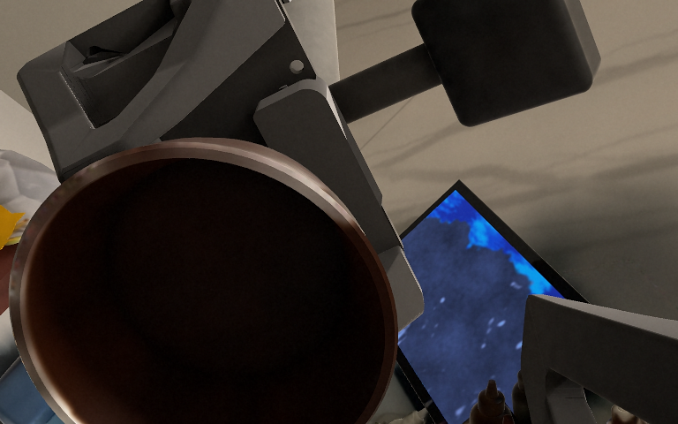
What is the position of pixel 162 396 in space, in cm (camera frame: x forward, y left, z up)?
(15.8, 3.6, -3.7)

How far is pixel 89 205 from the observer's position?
0.138 m

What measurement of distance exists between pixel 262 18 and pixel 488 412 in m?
0.368

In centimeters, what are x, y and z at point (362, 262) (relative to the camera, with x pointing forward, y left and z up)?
(13.3, -0.4, -0.9)

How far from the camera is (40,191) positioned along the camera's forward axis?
18.99 inches

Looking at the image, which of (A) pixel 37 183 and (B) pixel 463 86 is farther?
(A) pixel 37 183

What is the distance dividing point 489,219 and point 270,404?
598 millimetres

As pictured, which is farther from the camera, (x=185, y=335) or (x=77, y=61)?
(x=77, y=61)

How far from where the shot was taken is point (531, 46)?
8.43 inches

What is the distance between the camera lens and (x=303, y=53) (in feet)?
0.731

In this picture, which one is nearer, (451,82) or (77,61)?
(77,61)

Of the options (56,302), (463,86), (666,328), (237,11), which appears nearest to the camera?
(666,328)

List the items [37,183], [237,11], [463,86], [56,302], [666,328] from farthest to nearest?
1. [37,183]
2. [463,86]
3. [237,11]
4. [56,302]
5. [666,328]

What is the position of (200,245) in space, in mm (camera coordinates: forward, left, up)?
(154, 28, -7)

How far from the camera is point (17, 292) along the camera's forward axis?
13.3 centimetres

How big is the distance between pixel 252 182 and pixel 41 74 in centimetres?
7.1

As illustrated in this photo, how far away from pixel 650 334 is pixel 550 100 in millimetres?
149

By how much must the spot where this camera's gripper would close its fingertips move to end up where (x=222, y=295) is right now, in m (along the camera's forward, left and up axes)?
(0.029, 0.010, 0.003)

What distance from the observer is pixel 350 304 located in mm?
154

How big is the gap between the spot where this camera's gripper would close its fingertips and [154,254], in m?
0.037

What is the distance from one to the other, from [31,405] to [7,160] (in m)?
0.183

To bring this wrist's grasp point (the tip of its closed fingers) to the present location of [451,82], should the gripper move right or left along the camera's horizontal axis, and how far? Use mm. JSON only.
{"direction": "right", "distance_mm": 47}

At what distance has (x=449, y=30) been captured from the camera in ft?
0.726

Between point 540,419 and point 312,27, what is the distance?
0.202 metres

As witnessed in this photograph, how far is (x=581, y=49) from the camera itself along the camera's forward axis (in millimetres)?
212

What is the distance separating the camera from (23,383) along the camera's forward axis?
55.4 cm

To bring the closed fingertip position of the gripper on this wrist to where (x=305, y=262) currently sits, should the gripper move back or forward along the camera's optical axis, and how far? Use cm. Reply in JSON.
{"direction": "forward", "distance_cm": 2.5}
